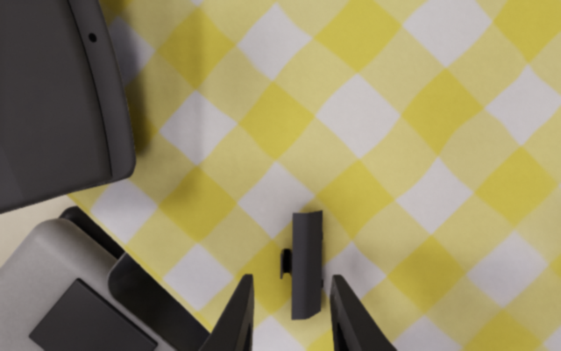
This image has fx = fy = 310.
<question>Camera-to-black battery cover at (302, 239) range, in cm? Return JSON.</question>
<answer>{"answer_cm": 16}</answer>
<question>Depth estimate for the spot at (117, 146), please. (in cm) Return JSON.</question>
<answer>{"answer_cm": 14}</answer>
<question>How much distance separates the camera from the spot at (92, 158), in cm? Return JSON.</question>
<answer>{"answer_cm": 13}</answer>
<question>Which one is closer up, the spot at (7, 84) or the spot at (76, 217)? Return JSON.</question>
<answer>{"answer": "spot at (7, 84)"}</answer>
<question>I'm wondering how far the spot at (22, 69) is from the black battery cover at (302, 239). (in cm) Return JSON.</question>
<answer>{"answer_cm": 13}</answer>
